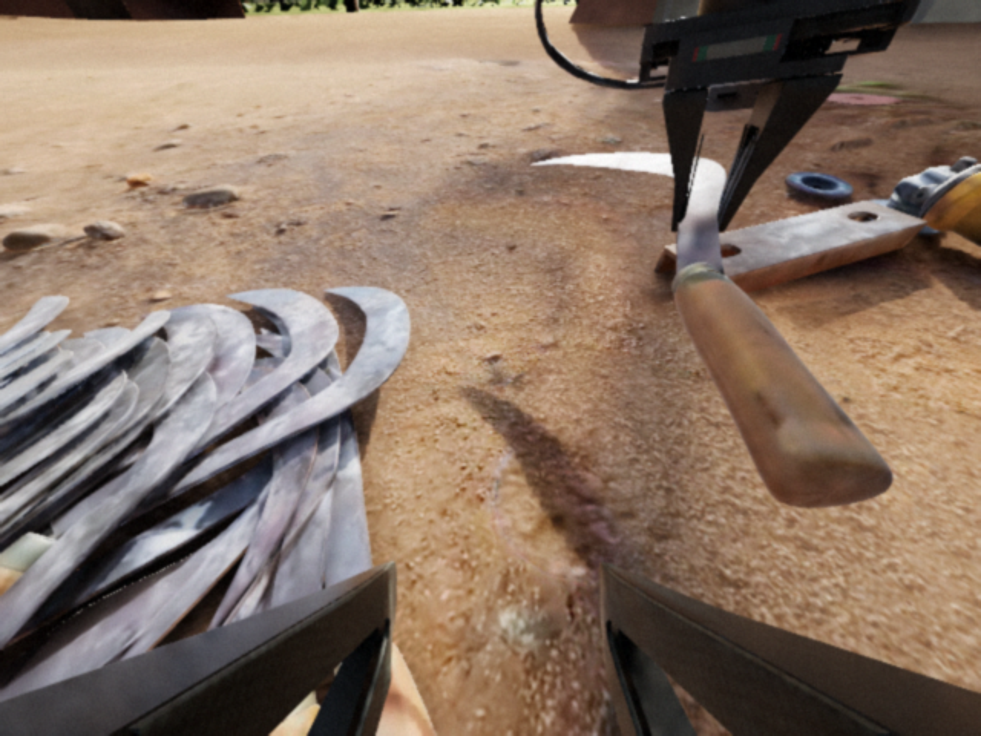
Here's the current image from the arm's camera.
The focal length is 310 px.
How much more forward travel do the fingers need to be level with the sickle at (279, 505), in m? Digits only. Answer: 0.115
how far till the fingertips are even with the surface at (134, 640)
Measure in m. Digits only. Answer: 0.081
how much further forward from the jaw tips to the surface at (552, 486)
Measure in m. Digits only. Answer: 0.151
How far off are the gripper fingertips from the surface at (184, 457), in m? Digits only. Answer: 0.236
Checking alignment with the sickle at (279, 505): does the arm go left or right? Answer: left
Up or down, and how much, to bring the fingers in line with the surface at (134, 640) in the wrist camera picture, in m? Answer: 0.081 down
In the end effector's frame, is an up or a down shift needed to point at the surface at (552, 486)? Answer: down
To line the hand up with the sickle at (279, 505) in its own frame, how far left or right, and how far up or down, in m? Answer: 0.130 left / 0.028 down
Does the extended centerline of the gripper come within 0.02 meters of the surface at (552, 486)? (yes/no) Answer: no
